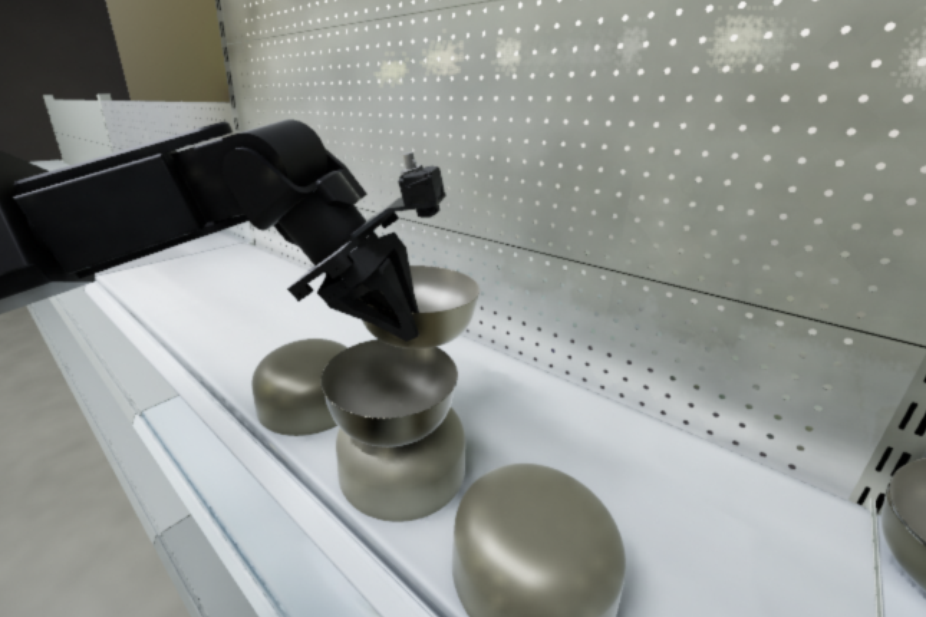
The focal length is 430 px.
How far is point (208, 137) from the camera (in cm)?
32.7
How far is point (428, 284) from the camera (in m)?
0.483
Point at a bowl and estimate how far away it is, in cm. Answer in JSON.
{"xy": [451, 316], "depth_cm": 37.9}
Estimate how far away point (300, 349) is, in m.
0.519
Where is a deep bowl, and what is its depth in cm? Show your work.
Pixel: (563, 568)
Opposite edges: (452, 563), (625, 563)
Size in the image = 625 - 452 = 173 px
True size ≈ 12.1 cm
Distance = focal length * true size / size in the image = 430 * 12.1 / 173 = 30.1 cm
